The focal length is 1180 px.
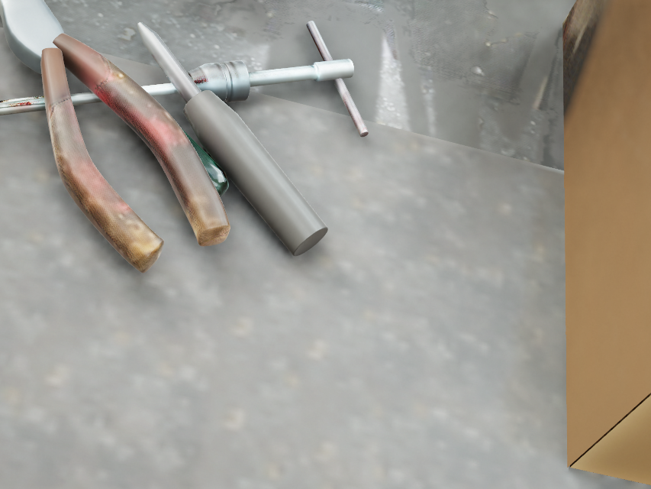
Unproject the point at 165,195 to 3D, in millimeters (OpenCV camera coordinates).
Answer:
(-80, -25, 590)

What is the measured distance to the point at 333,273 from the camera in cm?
59.0

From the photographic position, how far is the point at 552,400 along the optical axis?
1.910 ft

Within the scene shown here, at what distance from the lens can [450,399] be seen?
568 mm

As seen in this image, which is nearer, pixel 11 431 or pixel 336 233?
pixel 11 431

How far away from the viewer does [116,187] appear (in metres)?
0.585

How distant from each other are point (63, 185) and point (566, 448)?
0.276m

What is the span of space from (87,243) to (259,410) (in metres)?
0.116

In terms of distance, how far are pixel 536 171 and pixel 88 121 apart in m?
0.247

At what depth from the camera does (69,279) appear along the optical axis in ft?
1.809

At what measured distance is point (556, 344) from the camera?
601mm

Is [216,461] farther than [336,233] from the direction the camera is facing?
No

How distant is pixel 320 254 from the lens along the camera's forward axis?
0.594m

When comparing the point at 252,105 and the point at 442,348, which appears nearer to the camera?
the point at 442,348

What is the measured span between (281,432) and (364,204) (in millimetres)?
140

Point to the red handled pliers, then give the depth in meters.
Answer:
(25, 20), 0.589 meters

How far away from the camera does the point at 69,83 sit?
612 millimetres

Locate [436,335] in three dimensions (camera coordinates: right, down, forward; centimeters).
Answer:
(5.5, 4.5, 58.6)
